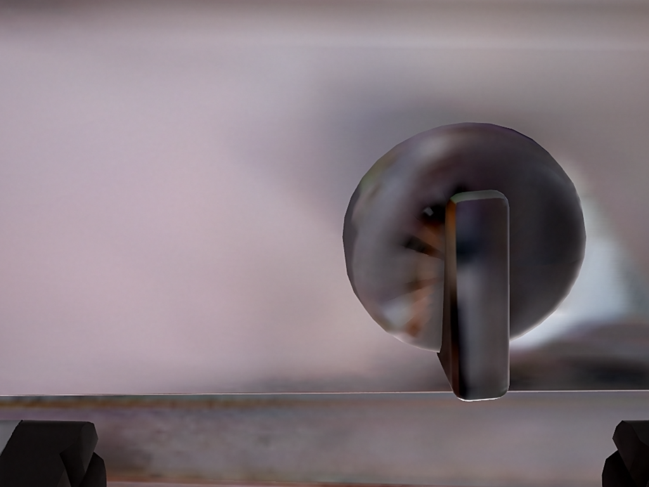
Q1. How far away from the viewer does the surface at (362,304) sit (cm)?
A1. about 13.1 cm

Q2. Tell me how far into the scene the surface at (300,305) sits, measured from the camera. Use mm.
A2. about 149 mm

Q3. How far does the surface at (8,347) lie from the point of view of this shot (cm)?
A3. about 15.3 cm

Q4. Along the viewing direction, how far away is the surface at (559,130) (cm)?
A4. about 12.7 cm

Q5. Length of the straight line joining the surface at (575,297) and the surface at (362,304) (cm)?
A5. about 5.4 cm

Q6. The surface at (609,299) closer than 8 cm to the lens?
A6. nope

